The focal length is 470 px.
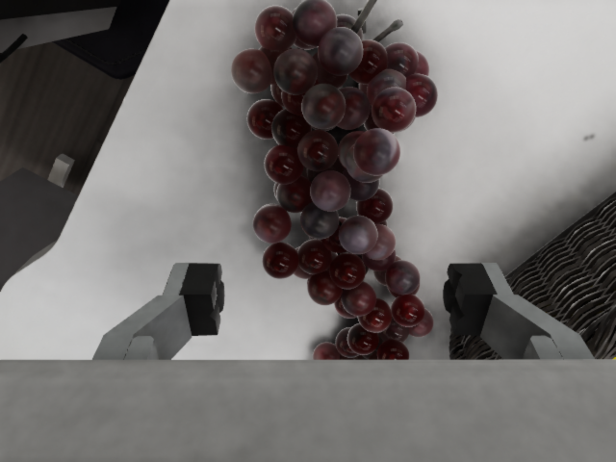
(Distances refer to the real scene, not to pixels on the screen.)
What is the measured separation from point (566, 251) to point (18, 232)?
0.91 meters

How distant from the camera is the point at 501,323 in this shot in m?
0.14

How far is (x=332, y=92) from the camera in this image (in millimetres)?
197

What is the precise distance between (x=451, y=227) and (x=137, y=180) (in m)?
0.19

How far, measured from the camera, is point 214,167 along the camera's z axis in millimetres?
261

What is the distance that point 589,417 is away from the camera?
95mm

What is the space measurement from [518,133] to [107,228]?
241mm

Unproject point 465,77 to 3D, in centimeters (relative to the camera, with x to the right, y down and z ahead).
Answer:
(8.1, -7.9, 23.9)

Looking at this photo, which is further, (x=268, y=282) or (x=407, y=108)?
(x=268, y=282)

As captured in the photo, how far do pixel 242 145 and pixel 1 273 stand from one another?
2.327ft

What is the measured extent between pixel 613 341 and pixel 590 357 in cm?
9.3

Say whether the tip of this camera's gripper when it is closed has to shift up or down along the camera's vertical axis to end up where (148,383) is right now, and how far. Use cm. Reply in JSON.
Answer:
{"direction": "down", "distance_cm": 1.8}

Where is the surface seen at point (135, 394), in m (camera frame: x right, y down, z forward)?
(-0.037, 0.035, 0.099)

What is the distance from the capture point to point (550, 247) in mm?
279

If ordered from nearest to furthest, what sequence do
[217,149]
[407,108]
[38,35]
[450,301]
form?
[450,301]
[407,108]
[217,149]
[38,35]

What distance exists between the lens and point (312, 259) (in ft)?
0.81

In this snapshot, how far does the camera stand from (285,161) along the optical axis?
0.718 feet

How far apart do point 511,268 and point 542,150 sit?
7.6 cm

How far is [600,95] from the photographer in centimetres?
24.3

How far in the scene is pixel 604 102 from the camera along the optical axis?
24.5 cm

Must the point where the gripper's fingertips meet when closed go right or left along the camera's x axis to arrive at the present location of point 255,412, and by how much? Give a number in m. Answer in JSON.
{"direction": "left", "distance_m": 0.020}

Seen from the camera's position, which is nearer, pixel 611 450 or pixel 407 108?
pixel 611 450

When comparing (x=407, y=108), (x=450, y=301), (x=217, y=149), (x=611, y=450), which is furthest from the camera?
(x=217, y=149)

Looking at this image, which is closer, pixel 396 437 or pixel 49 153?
pixel 396 437

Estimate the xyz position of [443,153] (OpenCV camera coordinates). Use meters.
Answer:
(0.075, -0.043, 0.258)

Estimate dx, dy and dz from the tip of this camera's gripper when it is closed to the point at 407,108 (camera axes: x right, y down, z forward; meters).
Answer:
(0.033, -0.067, 0.040)

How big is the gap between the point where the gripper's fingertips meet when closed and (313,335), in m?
0.17
